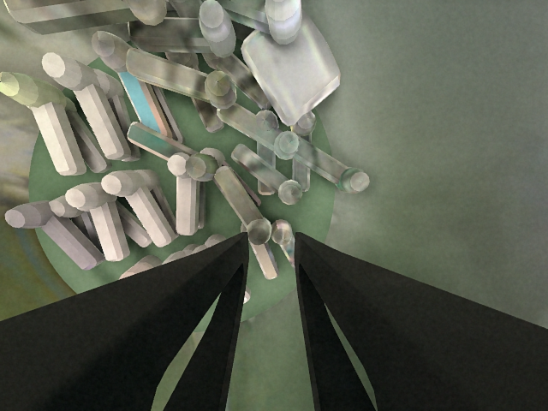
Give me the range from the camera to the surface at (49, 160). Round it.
Roughly 11 cm from the viewpoint.
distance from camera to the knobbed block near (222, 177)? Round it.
Estimated at 9 cm.
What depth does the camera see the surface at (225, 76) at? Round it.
7 cm or so.
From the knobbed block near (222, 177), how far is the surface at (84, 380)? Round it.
About 8 cm, straight-line.
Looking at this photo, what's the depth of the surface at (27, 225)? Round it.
The camera is 9 cm from the surface at (27, 225).
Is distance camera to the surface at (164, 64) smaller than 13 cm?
yes
